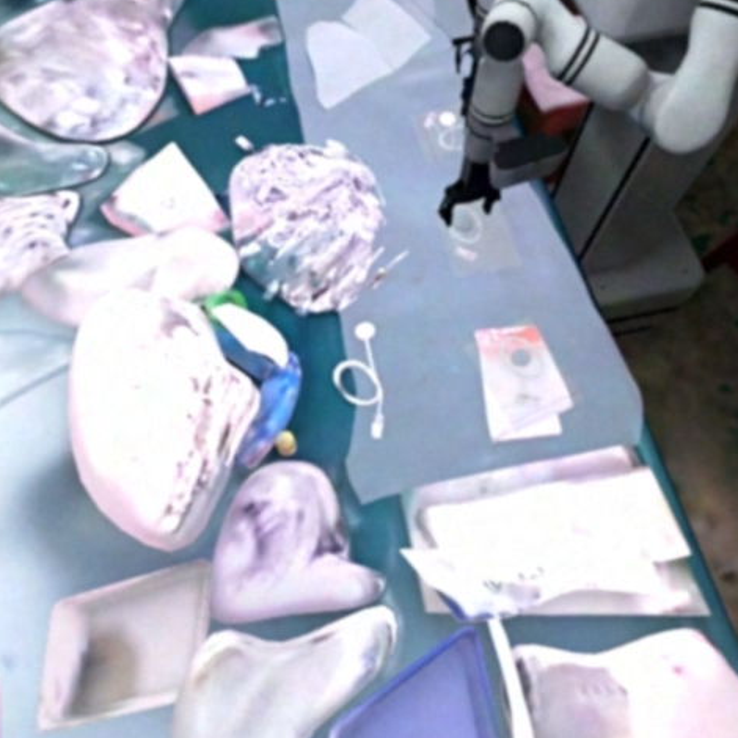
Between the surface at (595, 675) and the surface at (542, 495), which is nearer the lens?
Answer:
surface at (595, 675)
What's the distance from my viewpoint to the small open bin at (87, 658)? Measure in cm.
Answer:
70.1
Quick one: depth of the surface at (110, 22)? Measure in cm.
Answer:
110.9
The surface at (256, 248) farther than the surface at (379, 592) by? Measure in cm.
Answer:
17.4
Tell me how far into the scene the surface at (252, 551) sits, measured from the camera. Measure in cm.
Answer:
69.5
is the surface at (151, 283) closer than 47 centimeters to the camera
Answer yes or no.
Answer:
No
